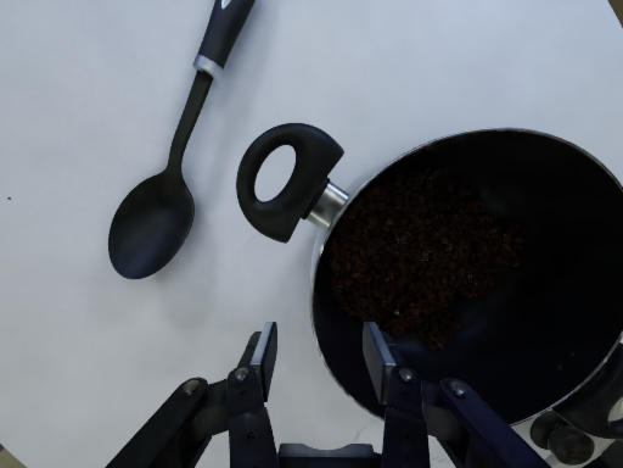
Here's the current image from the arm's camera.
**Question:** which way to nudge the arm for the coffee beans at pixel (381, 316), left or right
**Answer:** Right, that's it.

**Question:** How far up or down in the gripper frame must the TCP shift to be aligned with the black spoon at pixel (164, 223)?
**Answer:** Moving 5.0 cm up aligns it.

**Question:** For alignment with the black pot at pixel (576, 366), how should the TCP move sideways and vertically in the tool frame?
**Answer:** The move is 21.7 cm to the right and 5.7 cm down.

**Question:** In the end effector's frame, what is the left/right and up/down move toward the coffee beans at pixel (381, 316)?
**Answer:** The alignment correction needed for the coffee beans at pixel (381, 316) in the tool frame is 8.0 cm to the right and 6.4 cm down.

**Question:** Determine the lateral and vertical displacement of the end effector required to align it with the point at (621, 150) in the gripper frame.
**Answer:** Roughly 33.4 cm to the right and 12.9 cm up.

